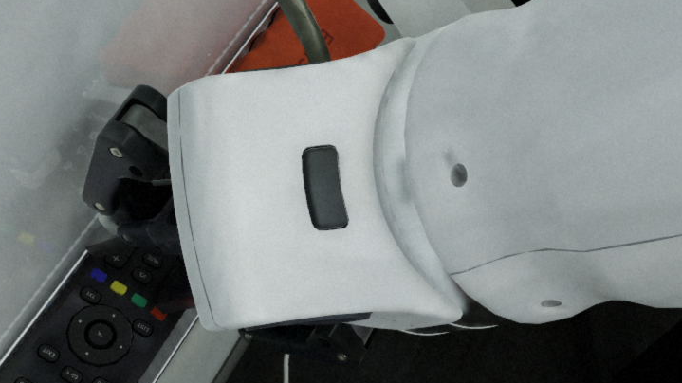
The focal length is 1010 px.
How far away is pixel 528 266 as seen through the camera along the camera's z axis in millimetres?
246

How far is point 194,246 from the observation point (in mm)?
251

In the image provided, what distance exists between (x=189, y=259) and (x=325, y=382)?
1.252m

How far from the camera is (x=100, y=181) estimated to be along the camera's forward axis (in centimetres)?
37.8

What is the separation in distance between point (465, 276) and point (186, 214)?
71 mm

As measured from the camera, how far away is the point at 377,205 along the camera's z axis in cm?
26.2

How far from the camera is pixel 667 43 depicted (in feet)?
0.650

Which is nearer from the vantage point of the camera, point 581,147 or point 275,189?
point 581,147

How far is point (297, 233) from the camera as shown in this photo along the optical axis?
0.829 feet

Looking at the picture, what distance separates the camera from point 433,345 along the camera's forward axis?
153.9cm

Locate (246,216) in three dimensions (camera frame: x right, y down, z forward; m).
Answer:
(-0.023, 0.006, 0.248)

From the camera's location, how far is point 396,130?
0.259 metres

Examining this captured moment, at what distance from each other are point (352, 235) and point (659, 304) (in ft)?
0.253

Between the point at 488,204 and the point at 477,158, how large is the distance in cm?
1.1

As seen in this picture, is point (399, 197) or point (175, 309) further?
point (175, 309)

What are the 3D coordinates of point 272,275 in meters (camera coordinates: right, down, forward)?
(-0.017, 0.021, 0.249)

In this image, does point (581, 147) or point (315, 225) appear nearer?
point (581, 147)

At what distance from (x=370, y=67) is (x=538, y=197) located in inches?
2.54

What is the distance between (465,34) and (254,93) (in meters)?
0.056

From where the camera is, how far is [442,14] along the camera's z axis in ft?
1.104

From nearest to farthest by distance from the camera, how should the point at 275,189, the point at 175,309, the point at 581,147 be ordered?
the point at 581,147 < the point at 275,189 < the point at 175,309

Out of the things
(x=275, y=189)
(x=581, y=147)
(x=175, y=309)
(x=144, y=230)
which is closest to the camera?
(x=581, y=147)

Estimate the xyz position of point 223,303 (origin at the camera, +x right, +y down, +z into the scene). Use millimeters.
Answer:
(-29, 27, 246)
